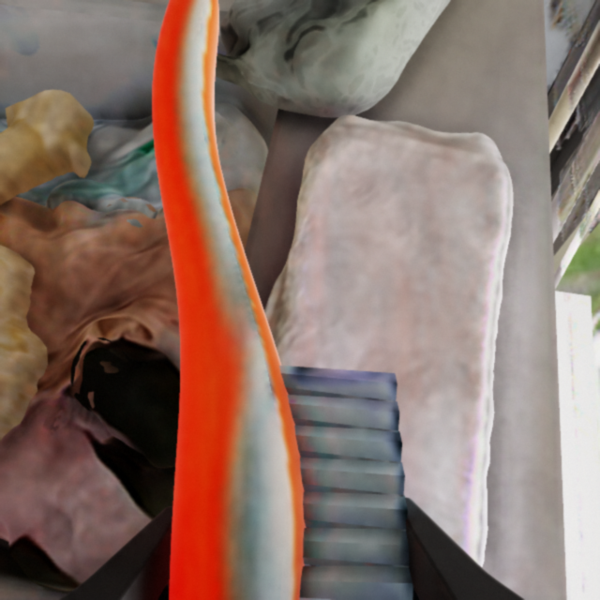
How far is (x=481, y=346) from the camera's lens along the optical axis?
0.743 ft

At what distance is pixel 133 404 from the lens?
31.7cm

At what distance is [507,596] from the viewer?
7.8 cm

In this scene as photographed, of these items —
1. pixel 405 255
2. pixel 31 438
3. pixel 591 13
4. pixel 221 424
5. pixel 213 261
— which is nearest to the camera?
pixel 221 424

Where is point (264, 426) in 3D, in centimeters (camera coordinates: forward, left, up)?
(10.3, 0.6, -2.2)

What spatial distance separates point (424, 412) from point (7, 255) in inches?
9.21

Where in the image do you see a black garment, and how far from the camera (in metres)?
[139,419], 0.309 metres

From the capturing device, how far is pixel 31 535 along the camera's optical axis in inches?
12.61

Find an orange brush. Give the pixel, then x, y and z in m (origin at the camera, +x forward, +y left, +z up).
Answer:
(296, 502), at (0.101, 0.001, -0.035)

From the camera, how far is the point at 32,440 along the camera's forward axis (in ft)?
1.04

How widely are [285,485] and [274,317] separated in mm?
144

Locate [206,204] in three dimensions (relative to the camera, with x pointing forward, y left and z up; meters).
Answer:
(0.133, 0.021, 0.021)

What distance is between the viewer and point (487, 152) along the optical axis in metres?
0.26

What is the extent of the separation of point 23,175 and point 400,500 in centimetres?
31.7

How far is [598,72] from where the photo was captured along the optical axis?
681 millimetres

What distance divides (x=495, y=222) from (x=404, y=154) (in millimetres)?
50

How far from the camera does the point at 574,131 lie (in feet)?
2.51

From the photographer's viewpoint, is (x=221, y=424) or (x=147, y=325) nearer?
(x=221, y=424)

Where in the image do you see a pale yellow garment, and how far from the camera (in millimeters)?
[60, 125], 349 millimeters

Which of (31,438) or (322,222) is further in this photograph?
(31,438)
